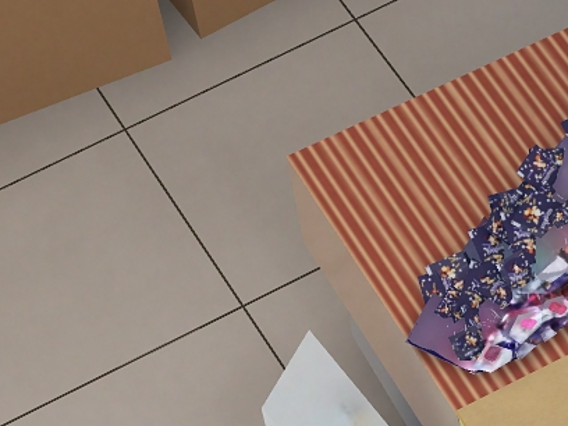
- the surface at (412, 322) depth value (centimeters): 283
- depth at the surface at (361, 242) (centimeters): 289
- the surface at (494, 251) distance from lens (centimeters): 284
